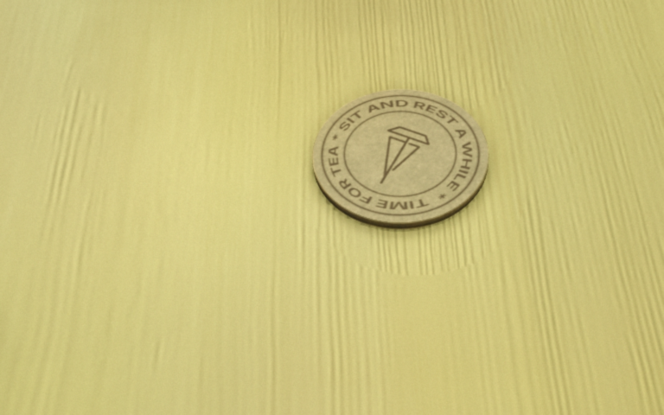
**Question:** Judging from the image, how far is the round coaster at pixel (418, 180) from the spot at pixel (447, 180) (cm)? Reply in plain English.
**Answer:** Straight-line distance, the round coaster at pixel (418, 180) to the spot at pixel (447, 180): 1.6 cm.

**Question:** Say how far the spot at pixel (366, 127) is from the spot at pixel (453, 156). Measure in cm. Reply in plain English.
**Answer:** The vector from the spot at pixel (366, 127) to the spot at pixel (453, 156) has a length of 5.4 cm.

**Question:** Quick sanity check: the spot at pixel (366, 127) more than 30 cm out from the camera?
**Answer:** Yep.

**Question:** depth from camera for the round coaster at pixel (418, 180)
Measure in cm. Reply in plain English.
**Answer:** Looking through the camera, the round coaster at pixel (418, 180) is about 51.8 cm away.

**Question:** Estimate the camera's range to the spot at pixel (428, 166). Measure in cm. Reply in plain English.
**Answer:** The z-distance from the camera to the spot at pixel (428, 166) is 52.3 cm.

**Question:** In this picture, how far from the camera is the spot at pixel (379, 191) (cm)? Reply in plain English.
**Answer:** Seen from the camera, the spot at pixel (379, 191) lies at a depth of 51.5 cm.

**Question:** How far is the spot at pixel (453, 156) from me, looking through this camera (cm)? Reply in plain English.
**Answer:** The spot at pixel (453, 156) is at a depth of 52.6 cm.

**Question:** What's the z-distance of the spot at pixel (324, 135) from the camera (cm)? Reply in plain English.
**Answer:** Measured from the camera, the spot at pixel (324, 135) is 54.2 cm away.

